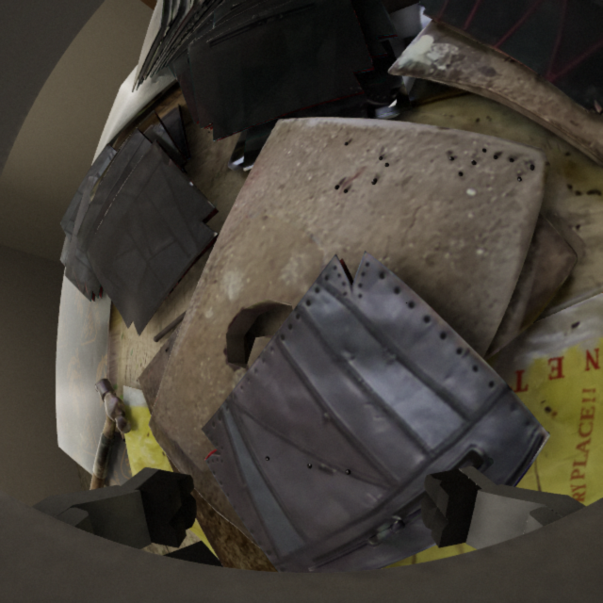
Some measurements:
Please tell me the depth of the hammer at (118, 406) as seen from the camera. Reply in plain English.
Depth: 349 mm.

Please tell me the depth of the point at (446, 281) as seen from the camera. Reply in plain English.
Depth: 170 mm.

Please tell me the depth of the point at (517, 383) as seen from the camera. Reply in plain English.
Depth: 163 mm.

